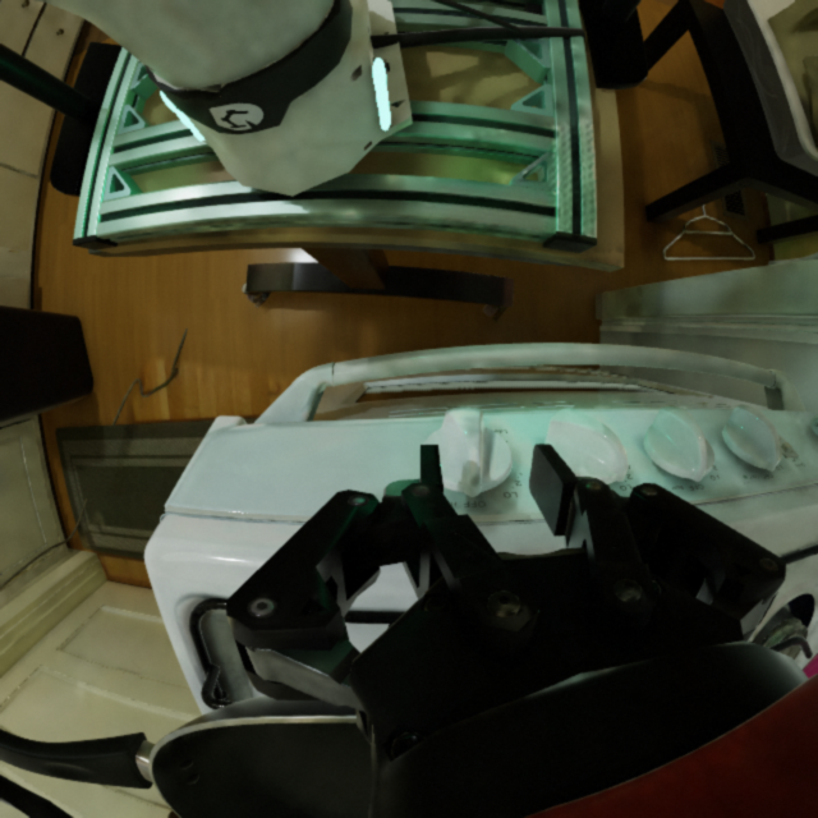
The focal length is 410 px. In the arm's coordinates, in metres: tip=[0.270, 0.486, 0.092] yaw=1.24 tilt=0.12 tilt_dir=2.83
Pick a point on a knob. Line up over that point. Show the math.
Knob: at (753, 424)
Going straight down, the gripper lands at: (473, 443)
Error right in the image ≈ 0.206 m
Error up in the image ≈ 0.005 m
Image right, in the arm's axes = (cos(yaw), sin(yaw)) = (cos(1.24), sin(1.24)) = (0.325, 0.946)
Image up, in the arm's axes = (-sin(yaw), cos(yaw)) = (-0.946, 0.325)
Move = error right × image right + error up × image up = 0.206 × (0.325, 0.946) + 0.005 × (-0.946, 0.325) = (0.062, 0.197) m
Goal = tip + move = (0.270, 0.486) + (0.062, 0.197) = (0.332, 0.683) m
Length of the move = √(0.062² + 0.197²) = 0.207 m
Lined up to begin with (within 0.02 m)? 0.207 ≥ 0.02, so no
